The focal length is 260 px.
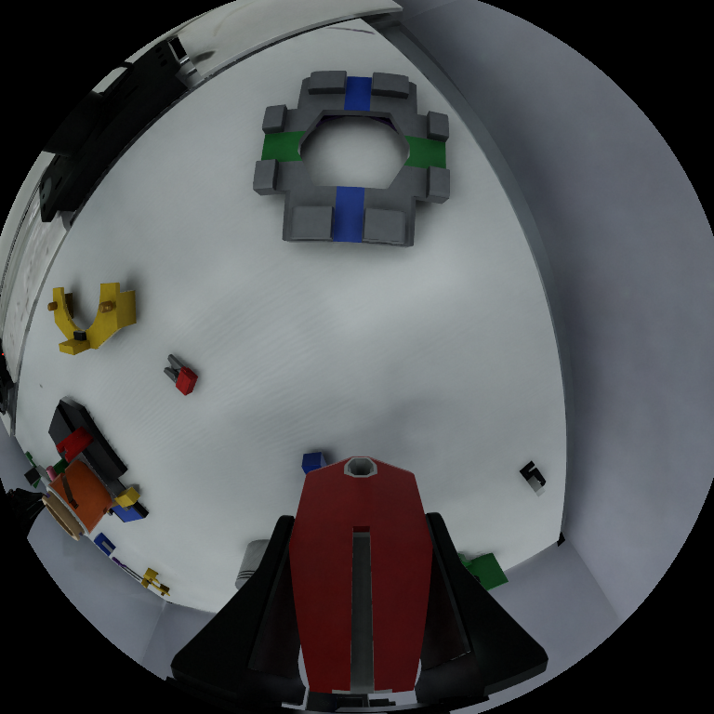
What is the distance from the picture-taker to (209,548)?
24.2 cm

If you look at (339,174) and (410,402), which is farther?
(410,402)

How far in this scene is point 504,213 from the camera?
0.134 m

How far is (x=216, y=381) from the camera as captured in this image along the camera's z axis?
167mm

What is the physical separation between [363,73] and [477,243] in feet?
0.484

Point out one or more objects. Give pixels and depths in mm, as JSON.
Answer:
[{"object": "clip", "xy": [181, 381], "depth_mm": 156}, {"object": "yellow half-ring bracket", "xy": [119, 313], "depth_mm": 131}]

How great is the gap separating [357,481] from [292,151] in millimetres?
162

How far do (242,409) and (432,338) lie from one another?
0.141m

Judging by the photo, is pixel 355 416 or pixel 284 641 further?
pixel 355 416

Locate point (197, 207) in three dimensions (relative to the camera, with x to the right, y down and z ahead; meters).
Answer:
(-0.106, -0.099, 0.130)

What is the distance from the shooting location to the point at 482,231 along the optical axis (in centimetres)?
13.9

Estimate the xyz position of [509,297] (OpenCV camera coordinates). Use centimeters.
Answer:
(10.3, -4.0, 15.1)

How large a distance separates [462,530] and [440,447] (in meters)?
0.136

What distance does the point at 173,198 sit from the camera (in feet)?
0.414

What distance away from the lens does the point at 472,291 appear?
151 millimetres

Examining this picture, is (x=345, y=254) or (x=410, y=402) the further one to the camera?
(x=410, y=402)

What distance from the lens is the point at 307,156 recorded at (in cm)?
12.4

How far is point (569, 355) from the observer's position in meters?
0.191
